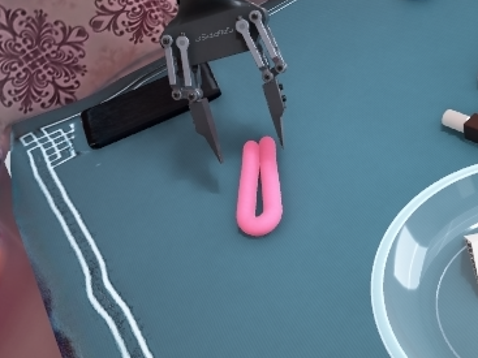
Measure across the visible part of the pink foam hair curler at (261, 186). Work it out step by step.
Real size ≈ 3.9 cm
Edges: (239, 186), (280, 186)
Apparent size = 280 - 239 = 41 px
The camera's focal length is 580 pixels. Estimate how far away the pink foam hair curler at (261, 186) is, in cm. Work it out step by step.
Depth = focal length × real size / apparent size = 580 × 3.9 / 41 = 55.2 cm
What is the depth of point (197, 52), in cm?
49.3
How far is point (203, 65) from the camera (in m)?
0.716
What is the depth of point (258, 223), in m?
0.513
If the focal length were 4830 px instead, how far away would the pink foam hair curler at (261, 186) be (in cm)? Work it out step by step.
Depth = focal length × real size / apparent size = 4830 × 3.9 / 41 = 459.4 cm
